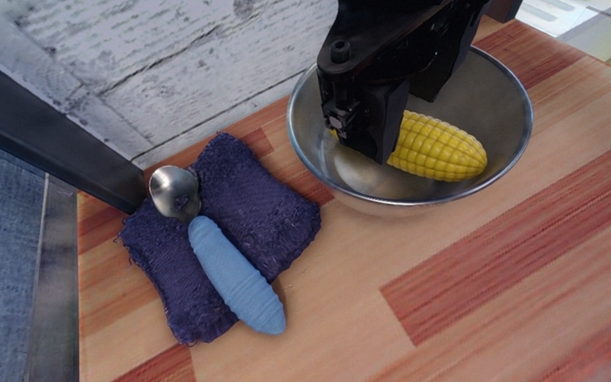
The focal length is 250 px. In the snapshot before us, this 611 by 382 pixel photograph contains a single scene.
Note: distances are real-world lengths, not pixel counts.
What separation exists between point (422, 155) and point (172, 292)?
0.519 ft

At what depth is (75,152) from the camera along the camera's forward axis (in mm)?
141

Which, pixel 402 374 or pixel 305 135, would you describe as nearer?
pixel 402 374

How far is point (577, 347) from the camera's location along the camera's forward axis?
0.107m

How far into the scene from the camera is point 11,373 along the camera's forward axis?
5.54 inches

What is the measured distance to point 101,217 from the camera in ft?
0.620

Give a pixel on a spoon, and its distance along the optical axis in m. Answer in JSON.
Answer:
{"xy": [248, 295], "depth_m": 0.126}

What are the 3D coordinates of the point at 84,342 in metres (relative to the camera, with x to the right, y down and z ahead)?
(-0.133, 0.091, 0.147)

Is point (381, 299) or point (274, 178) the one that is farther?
point (274, 178)

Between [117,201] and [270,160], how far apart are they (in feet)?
0.343

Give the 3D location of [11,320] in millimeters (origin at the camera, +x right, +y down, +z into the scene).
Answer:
(-183, 81, 153)

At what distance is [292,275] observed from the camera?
143mm

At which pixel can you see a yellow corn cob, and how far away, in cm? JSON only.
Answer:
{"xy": [424, 136], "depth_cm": 12.1}

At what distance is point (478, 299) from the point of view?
0.399 feet

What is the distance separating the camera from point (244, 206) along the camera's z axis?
159 millimetres

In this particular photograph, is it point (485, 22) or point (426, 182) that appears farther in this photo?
point (485, 22)

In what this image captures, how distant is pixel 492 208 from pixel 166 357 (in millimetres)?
200

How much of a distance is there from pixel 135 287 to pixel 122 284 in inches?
0.41

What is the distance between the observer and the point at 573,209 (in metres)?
0.132
